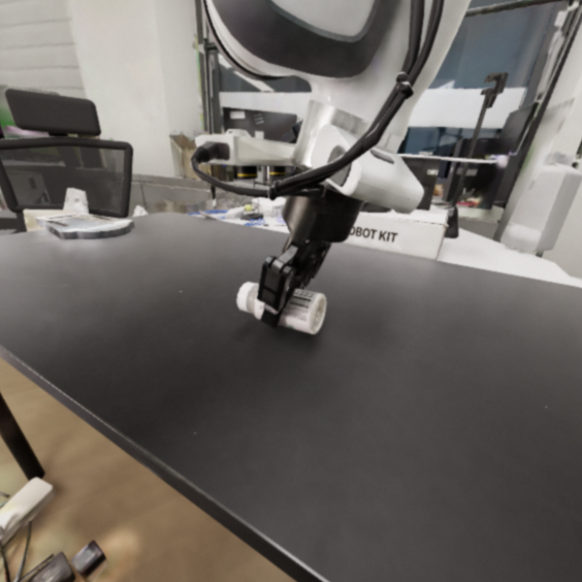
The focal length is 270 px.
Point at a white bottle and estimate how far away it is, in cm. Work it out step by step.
Location: (310, 305)
Opposite edges: (298, 330), (309, 291)
Size in pixels = sqrt((309 - 298)**2 + (330 - 291)**2) = 41 px
Actual size ~ 4.8 cm
Distance from the camera = focal length * actual size / size in pixels = 270 * 4.8 / 41 = 31.6 cm
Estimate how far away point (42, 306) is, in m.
0.389
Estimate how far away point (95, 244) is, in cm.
65.8
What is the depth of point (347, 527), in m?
0.174
